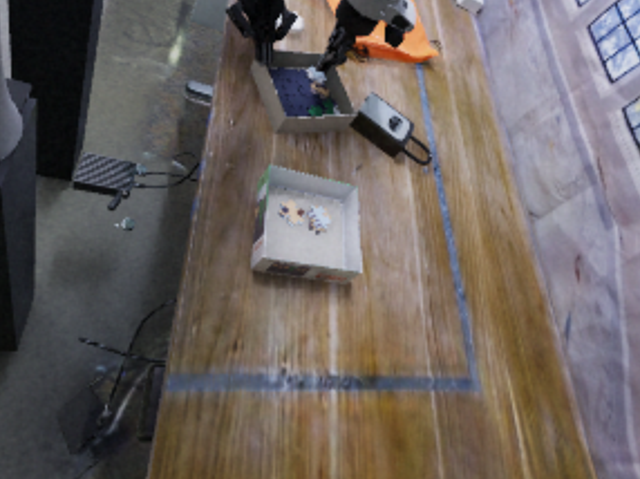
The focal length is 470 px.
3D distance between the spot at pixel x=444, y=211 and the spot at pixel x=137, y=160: 1.14 m
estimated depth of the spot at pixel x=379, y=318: 0.77 m
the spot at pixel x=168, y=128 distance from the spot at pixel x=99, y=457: 1.03 m
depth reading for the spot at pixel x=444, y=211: 0.93 m
